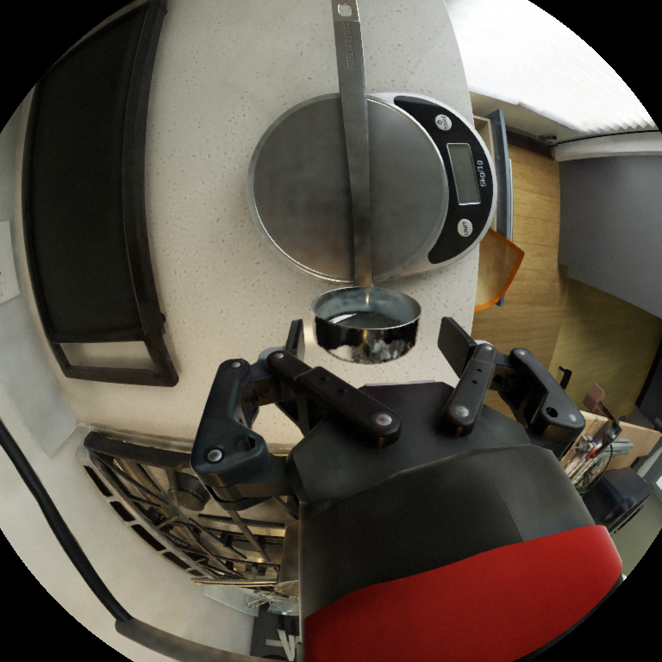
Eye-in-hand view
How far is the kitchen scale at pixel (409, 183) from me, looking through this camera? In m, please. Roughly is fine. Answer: It's roughly 0.16 m from the lens.
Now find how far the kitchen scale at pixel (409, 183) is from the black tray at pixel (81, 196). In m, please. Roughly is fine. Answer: ~0.32 m
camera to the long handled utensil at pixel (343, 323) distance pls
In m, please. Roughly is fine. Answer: Roughly 0.19 m from the viewpoint.
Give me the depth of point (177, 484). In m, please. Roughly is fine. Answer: Maybe 0.35 m.
